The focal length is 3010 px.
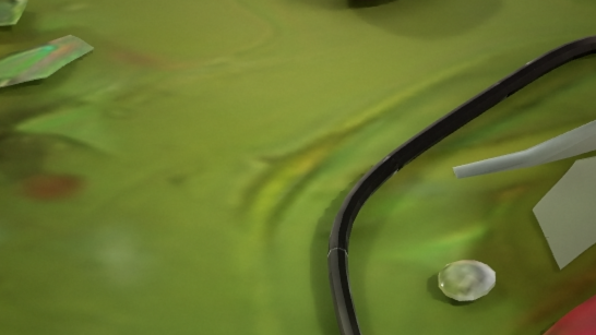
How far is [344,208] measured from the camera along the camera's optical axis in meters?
0.65

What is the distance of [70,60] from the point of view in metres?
0.71

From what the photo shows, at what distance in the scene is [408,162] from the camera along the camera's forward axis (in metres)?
0.67

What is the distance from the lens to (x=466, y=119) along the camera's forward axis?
0.68 metres

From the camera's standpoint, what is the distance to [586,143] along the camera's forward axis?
0.67 metres

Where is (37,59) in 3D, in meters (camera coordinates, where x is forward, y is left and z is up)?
(0.712, 0.062, 0.026)

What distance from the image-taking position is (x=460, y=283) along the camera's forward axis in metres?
0.62

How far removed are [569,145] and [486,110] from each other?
1.00 inches

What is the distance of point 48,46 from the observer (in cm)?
71.9

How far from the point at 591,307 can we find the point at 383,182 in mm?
68

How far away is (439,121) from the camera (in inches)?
26.51

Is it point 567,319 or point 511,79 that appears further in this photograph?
point 511,79

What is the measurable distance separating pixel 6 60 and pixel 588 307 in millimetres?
174

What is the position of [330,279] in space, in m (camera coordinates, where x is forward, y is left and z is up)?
(0.627, -0.007, -0.023)

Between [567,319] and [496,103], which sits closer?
[567,319]

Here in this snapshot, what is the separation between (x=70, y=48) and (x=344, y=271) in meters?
0.12
